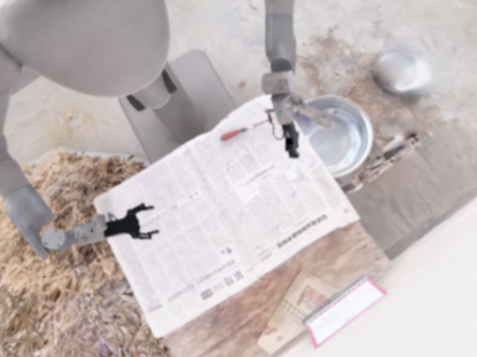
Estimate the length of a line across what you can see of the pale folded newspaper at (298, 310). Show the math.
Physical size ≈ 27.9 cm
Edges: (272, 353), (319, 279)
Size in pixels = sqrt((319 - 272)^2 + (353 - 279)^2) = 88 px
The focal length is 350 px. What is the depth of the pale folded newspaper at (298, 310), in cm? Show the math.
Distance from the camera = focal length * physical size / size in pixels = 350 * 27.9 / 88 = 111.0 cm
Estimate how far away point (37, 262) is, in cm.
177.1
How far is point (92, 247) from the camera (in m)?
1.751
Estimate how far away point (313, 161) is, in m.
1.227
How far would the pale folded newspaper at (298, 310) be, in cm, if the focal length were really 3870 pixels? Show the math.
Distance from the camera = focal length * physical size / size in pixels = 3870 * 27.9 / 88 = 1227.0 cm
